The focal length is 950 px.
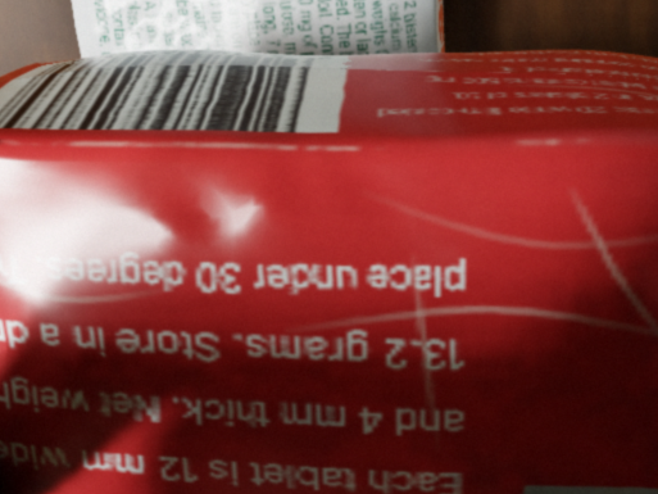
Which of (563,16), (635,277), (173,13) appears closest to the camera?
(635,277)

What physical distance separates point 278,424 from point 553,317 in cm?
2.4

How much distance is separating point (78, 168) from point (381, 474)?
0.035 meters

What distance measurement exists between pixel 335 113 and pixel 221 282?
0.017 m

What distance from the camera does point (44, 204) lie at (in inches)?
2.99

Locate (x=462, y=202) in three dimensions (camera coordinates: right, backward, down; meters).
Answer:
(0.010, -0.072, -0.003)

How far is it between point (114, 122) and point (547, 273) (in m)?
0.037

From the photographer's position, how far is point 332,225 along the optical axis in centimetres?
7.4

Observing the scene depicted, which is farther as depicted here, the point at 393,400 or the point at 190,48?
the point at 190,48

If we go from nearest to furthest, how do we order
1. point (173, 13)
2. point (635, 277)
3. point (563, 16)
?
point (635, 277) → point (173, 13) → point (563, 16)

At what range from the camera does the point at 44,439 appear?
0.269 ft

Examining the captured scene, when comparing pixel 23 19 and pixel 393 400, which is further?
pixel 23 19

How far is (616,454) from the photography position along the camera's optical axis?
0.247 feet

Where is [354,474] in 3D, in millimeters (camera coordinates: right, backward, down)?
(2, -78, 19)

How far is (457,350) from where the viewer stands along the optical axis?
0.074 metres

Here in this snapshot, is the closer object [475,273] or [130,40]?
[475,273]

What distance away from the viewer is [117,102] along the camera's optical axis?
0.081 m

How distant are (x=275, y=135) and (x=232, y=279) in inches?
0.47

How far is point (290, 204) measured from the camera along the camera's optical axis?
0.242 ft

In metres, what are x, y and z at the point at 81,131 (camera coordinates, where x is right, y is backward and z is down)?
(-0.020, -0.077, -0.009)

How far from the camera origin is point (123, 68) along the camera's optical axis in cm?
8.7

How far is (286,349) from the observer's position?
0.075 metres

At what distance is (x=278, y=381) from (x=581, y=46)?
100 millimetres
